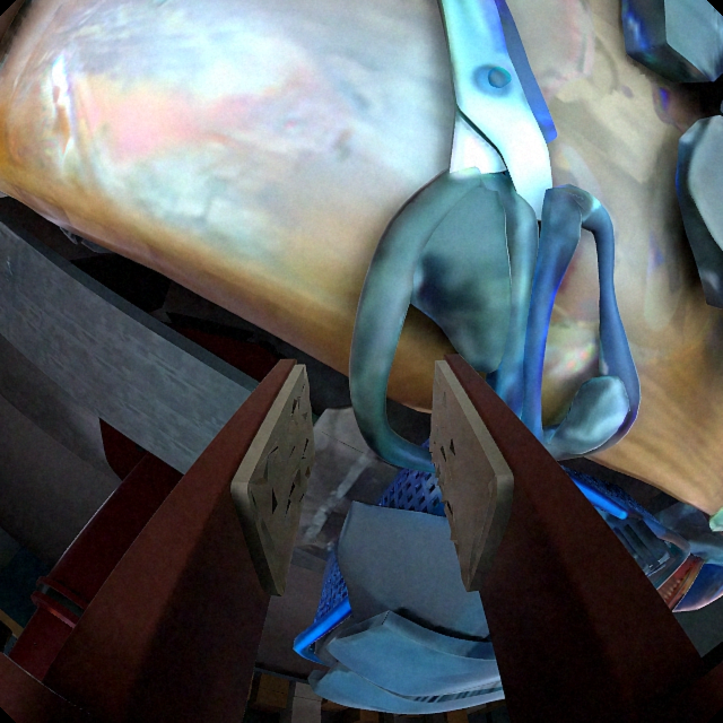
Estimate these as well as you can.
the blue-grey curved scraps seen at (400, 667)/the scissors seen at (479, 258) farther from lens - the blue-grey curved scraps
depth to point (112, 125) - 2.9 inches
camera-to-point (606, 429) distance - 3.3 inches
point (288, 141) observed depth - 3.1 inches
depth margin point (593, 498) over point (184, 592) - 10.0 inches
